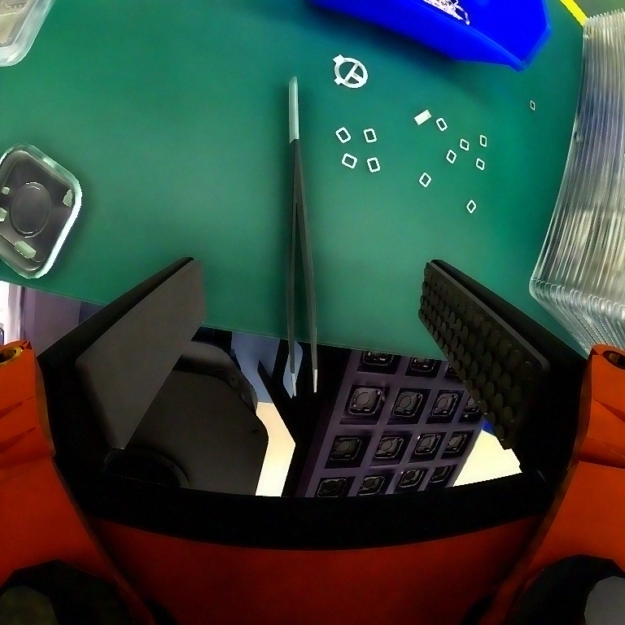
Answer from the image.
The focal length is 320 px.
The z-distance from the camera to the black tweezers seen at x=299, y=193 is 125 mm.
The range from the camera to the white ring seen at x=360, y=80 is 122 mm.
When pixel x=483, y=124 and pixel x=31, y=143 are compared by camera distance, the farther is pixel x=483, y=124.
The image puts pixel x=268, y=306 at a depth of 141 mm.
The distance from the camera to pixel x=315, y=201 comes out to 134 mm.
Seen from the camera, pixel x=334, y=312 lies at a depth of 151 mm.
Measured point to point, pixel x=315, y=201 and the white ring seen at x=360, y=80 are 65 mm apart.
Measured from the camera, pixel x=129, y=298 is 65 mm away.
